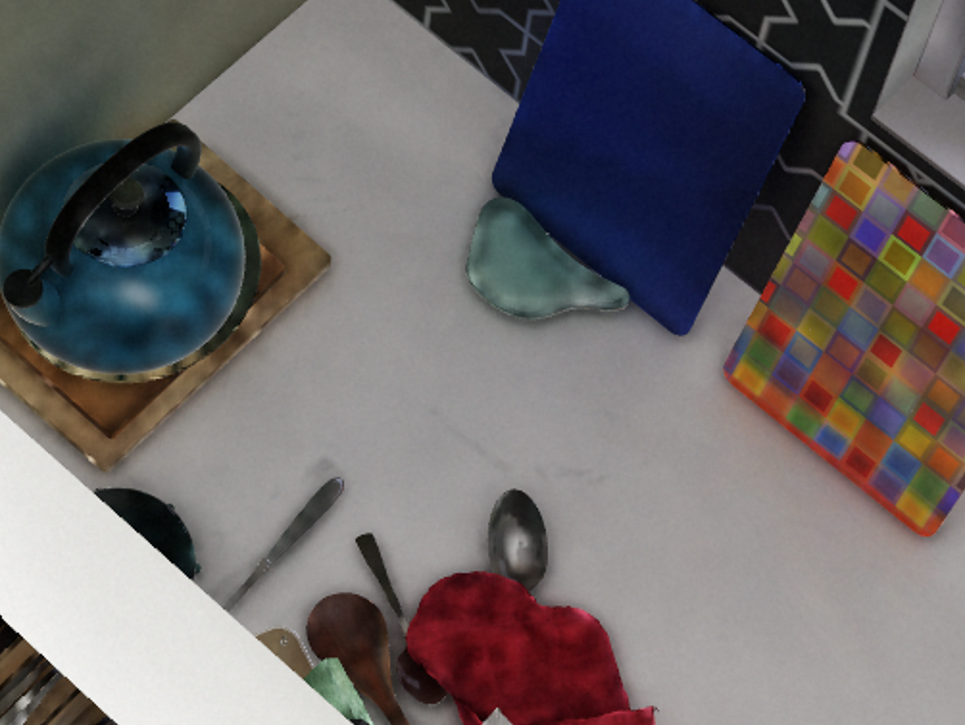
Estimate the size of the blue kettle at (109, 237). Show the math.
Real span ≈ 19.5 cm
Edge pixels: (67, 151), (172, 363)
Span in pixels = √((172 − 67)² + (363 − 151)²) = 237 px
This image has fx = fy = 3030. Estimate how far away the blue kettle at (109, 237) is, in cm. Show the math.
Distance = focal length × real span / span in pixels = 3030 × 19.5 / 237 = 249.3 cm
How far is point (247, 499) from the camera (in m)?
2.511
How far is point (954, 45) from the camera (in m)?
2.280
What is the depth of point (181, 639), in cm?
85.9
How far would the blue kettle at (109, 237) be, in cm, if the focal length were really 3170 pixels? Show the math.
Distance = focal length × real span / span in pixels = 3170 × 19.5 / 237 = 260.8 cm
